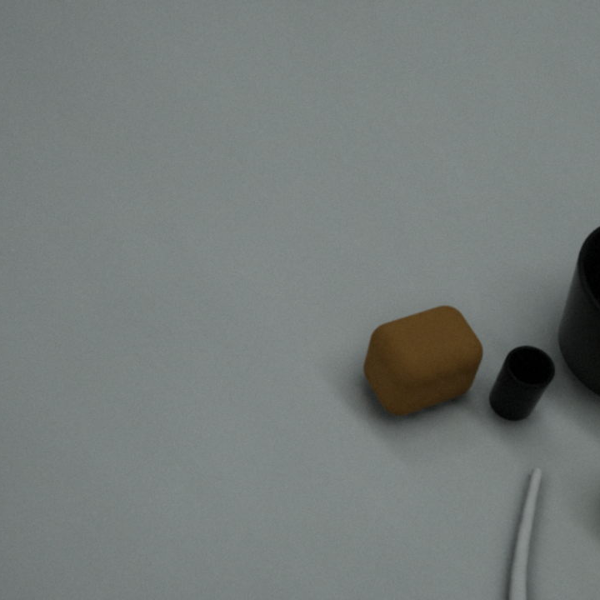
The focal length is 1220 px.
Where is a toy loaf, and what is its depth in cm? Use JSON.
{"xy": [394, 359], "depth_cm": 67.7}
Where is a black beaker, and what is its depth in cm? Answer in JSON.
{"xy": [512, 393], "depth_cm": 69.6}
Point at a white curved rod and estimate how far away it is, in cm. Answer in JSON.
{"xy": [518, 571], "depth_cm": 64.6}
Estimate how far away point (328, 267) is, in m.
0.772
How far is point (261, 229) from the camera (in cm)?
78.3
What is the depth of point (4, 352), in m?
0.694
